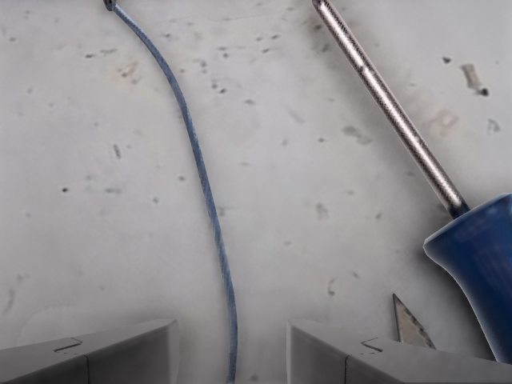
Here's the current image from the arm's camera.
**Question:** In the tool frame, what's the up-or-down component of the offset to the blue wire at pixel (202, 174) from the tool axis in cm? Reply in plain English.
**Answer:** In the gripper frame, the vertical correction needed to align with the blue wire at pixel (202, 174) is 3 centimetres up.

**Question:** left or right for pixel (71, 0)
Reply in plain English.
**Answer:** The lateral correction needed for pixel (71, 0) is to the left.

**Question:** Please state the horizontal and vertical adjustment that aligns the gripper's axis with pixel (474, 158). [cm] Reply in plain English.
**Answer:** You point straight at pixel (474, 158) after moving 6 centimetres right and 3 centimetres up.

**Question:** how far to pixel (46, 333) from the fingertips
[cm] Reply in plain English.
**Answer:** Distance from the fingertips to pixel (46, 333): 5 centimetres.

**Question:** In the gripper frame, how far must I translate up or down so I'm aligned with pixel (71, 0) in cm? Reply in plain English.
**Answer:** In the eye-in-hand camera, the up/down gap between the gripper's aim and pixel (71, 0) is 8 centimetres up.

